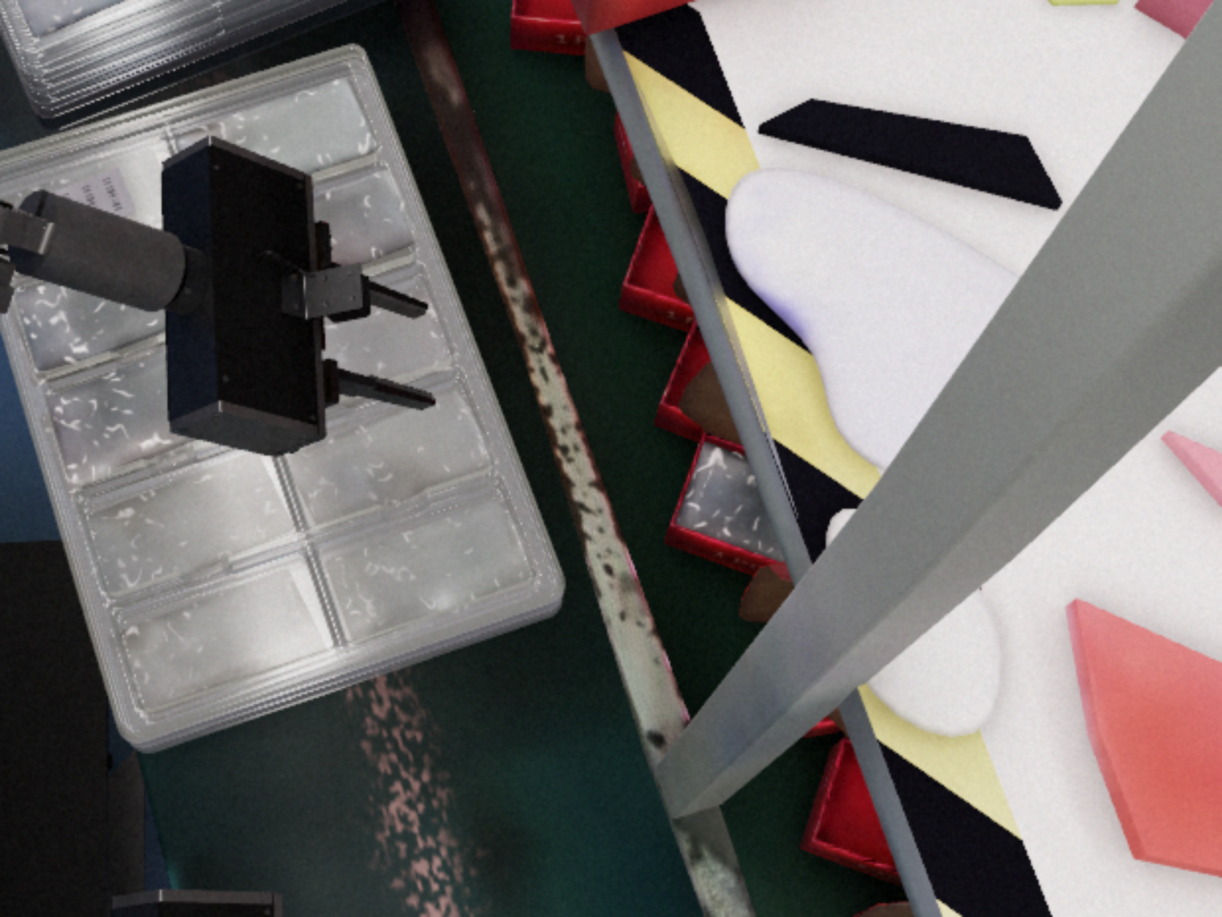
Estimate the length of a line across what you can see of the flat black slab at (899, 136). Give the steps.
True size ≈ 12.2 cm
Edges: (789, 108), (1048, 175)
Size in pixels = √((1048 - 789)² + (175 - 108)²) = 268 px
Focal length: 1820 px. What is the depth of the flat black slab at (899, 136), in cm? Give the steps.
Depth = focal length · true size / size in pixels = 1820 · 12.2 / 268 = 82.9 cm
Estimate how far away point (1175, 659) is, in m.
0.758
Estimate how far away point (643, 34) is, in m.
0.864
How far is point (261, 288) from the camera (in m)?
0.992
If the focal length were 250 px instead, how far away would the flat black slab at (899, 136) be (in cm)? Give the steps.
Depth = focal length · true size / size in pixels = 250 · 12.2 / 268 = 11.4 cm
